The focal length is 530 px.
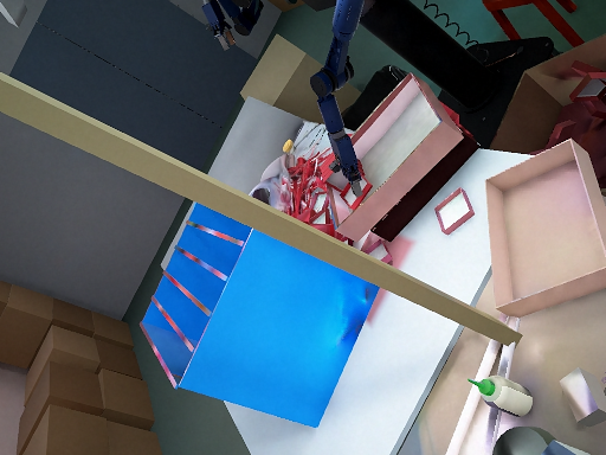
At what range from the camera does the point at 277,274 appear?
1.34 meters

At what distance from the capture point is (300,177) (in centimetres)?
215.2

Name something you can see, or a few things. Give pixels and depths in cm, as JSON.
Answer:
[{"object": "white glue bottle", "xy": [496, 395], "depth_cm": 95.0}, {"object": "open cardboard box", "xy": [398, 161], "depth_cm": 149.1}, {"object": "box lid", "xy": [447, 211], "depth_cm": 138.8}]

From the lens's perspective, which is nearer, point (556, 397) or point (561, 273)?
point (556, 397)

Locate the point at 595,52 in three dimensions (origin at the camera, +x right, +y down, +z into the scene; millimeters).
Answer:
(839, -500, 1531)

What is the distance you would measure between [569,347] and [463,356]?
23.9cm

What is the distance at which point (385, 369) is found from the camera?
1336mm

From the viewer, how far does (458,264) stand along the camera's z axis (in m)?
1.28

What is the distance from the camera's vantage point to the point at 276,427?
5.281 feet

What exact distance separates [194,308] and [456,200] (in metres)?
0.92

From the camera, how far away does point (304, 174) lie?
211.9cm

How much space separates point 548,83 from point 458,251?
766mm

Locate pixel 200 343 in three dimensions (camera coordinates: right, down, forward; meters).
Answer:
(-0.243, 0.274, 1.270)

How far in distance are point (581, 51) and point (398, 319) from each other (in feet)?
3.10

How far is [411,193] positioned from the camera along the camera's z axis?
144.2 centimetres

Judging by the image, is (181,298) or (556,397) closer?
(556,397)

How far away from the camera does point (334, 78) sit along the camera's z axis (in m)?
1.35

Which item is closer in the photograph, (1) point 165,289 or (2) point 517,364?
(2) point 517,364
